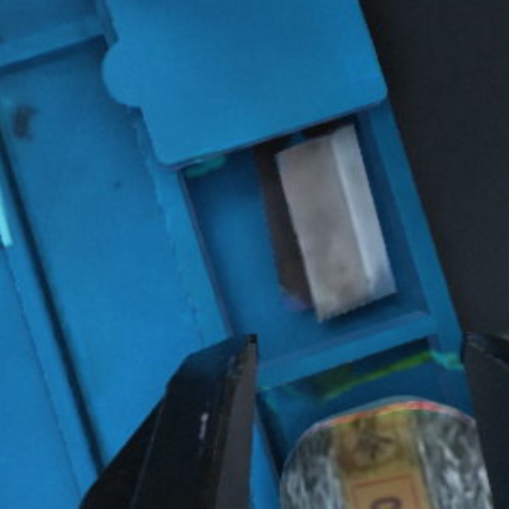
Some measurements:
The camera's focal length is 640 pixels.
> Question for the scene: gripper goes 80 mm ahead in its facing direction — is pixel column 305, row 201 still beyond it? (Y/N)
N
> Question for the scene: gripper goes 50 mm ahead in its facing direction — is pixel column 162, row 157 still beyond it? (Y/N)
N
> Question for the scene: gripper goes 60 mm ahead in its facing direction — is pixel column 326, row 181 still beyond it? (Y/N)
N
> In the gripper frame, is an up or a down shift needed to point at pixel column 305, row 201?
Shift up.
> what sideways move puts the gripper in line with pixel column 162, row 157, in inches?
Probably 1.5 in to the left.
